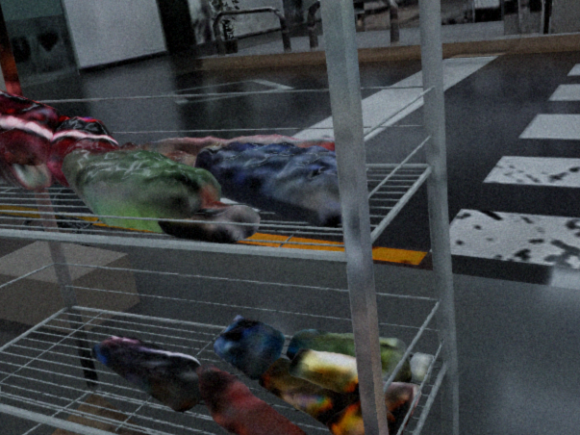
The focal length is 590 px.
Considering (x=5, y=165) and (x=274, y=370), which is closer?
(x=274, y=370)

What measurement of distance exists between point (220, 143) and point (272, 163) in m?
0.129

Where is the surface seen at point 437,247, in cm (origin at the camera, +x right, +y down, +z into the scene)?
(17.7, 3.6, 70.8)

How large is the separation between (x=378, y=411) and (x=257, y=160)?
276 millimetres

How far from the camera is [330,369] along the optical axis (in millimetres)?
663

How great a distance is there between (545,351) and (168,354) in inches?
38.66

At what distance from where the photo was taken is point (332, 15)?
41.0 cm

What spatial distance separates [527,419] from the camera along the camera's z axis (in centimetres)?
119.7

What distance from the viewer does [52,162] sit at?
78.6 centimetres

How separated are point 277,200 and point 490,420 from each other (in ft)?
2.862

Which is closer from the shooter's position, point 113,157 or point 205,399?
point 113,157

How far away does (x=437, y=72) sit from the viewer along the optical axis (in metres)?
0.641

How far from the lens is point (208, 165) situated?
26.46 inches

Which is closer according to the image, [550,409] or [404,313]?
[550,409]

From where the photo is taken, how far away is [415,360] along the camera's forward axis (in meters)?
0.734

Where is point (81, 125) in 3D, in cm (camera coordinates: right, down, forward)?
(-28.5, -12.6, 82.3)

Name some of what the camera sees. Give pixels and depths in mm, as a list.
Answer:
- white wire rack (353, 126): 434 mm
- snack packet (17, 150): 794 mm

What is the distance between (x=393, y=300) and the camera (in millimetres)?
1708
